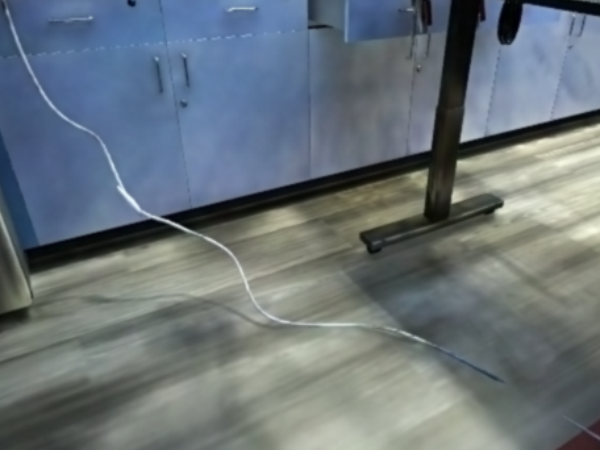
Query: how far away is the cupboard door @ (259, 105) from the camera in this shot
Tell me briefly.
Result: That's 1.78 meters.
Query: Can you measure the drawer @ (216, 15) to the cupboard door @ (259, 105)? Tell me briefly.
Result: About 0.33 meters.
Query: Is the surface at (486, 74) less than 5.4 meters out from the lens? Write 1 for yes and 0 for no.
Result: 1
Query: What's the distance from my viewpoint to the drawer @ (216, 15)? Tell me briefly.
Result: Depth: 1.58 meters.
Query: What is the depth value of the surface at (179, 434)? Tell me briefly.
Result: Roughly 1.13 meters.
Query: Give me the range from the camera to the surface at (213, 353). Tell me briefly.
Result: I'd estimate 1.34 meters.
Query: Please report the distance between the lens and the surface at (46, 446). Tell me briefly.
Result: I'd say 1.13 meters.
